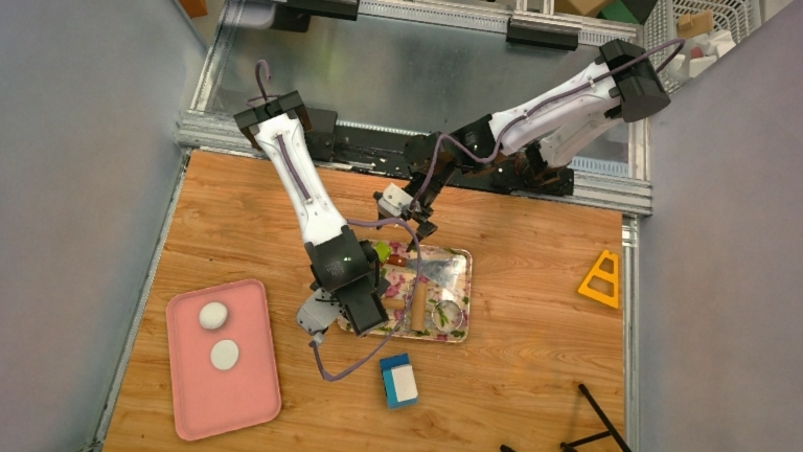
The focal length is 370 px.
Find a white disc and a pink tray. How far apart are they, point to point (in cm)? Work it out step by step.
White disc: at (228, 356), depth ≈ 82.0 cm
Pink tray: at (230, 398), depth ≈ 80.3 cm
Offset in the image plane ≈ 8.6 cm
Depth offset = 82.0 − 80.3 = 1.7 cm
Total distance = √(offset in the image plane² + depth offset²) = √(8.6² + 1.7²) = 8.8 cm
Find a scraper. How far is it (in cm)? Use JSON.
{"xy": [432, 269], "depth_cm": 88.0}
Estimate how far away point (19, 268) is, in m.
0.610
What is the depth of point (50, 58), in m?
0.606
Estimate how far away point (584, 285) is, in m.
0.876
